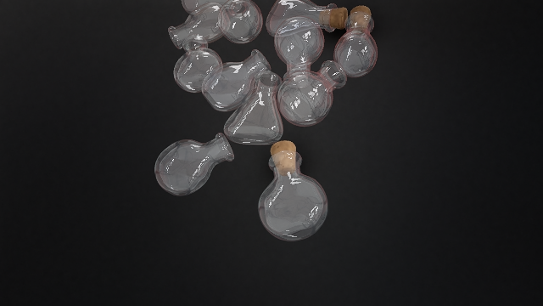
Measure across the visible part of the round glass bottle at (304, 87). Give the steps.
Physical span ≈ 1.7 cm
Opposite edges: (286, 77), (332, 103)
Span in the image = √((332 − 286)² + (103 − 77)²) = 53 px
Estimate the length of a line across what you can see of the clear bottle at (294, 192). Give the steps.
Physical span ≈ 1.9 cm
Opposite edges: (259, 217), (315, 179)
Span in the image = √((315 − 259)² + (217 − 179)²) = 68 px
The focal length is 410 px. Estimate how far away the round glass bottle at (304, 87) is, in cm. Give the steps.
Depth = focal length × physical span ÷ span in the image = 410 × 1.7 ÷ 53 = 13.2 cm
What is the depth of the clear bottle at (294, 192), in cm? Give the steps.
Depth = focal length × physical span ÷ span in the image = 410 × 1.9 ÷ 68 = 11.5 cm
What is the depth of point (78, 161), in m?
0.166
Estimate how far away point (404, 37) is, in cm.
14.7
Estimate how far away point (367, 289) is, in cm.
10.5
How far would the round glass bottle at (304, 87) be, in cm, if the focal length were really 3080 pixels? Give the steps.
Depth = focal length × physical span ÷ span in the image = 3080 × 1.7 ÷ 53 = 98.8 cm
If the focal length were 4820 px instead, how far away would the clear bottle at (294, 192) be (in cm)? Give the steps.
Depth = focal length × physical span ÷ span in the image = 4820 × 1.9 ÷ 68 = 134.7 cm
